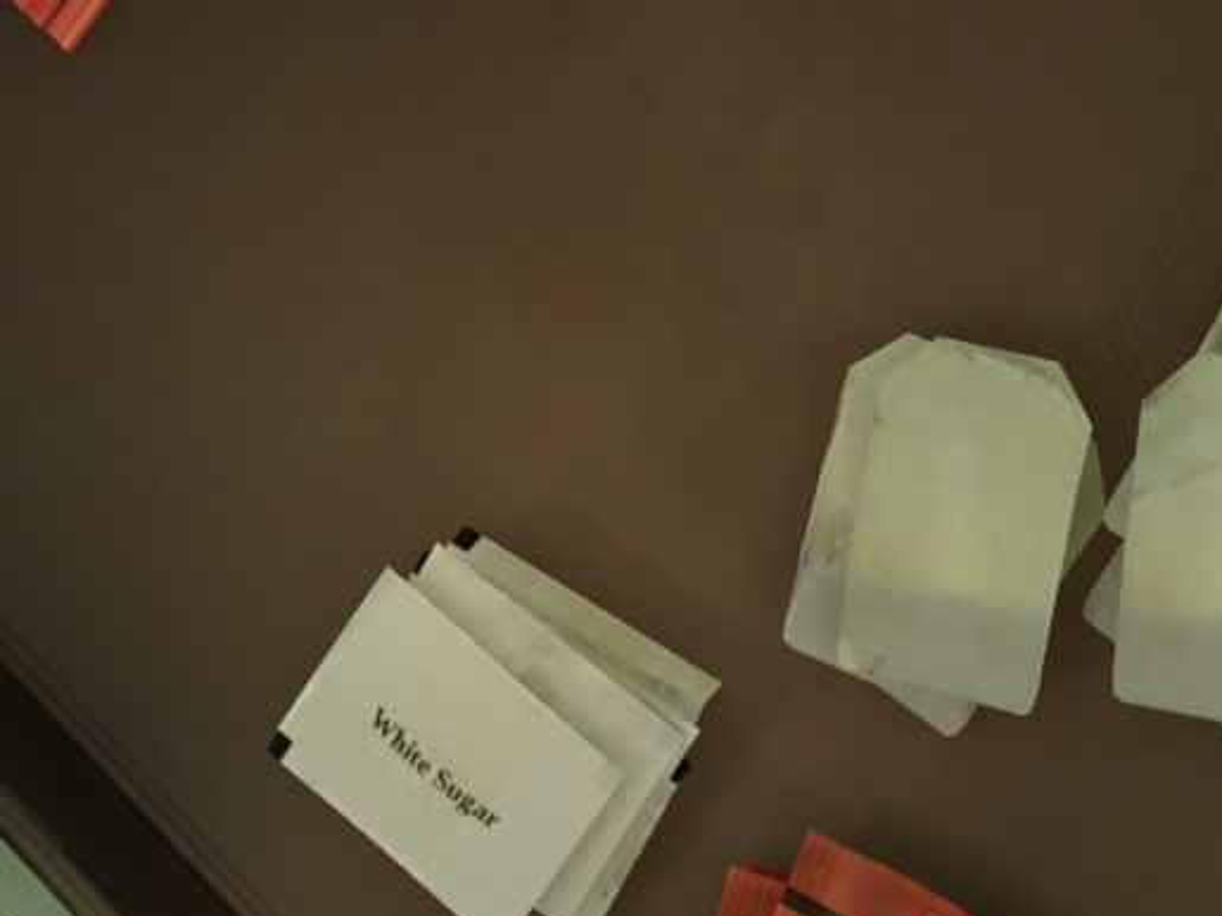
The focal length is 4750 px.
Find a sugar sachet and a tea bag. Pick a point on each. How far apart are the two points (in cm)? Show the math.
Sugar sachet: pixel (504, 817), depth: about 83.5 cm
Tea bag: pixel (962, 532), depth: about 81.0 cm
Offset in the image plane: about 9.4 cm
Depth offset = 83.5 - 81.0 = 2.5 cm
Total distance = sqrt(offset in the image plane^2 + depth offset^2) = sqrt(9.4^2 + 2.5^2) = 9.7 cm
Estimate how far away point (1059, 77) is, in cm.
80.7
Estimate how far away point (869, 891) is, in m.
0.829
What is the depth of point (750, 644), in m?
0.849
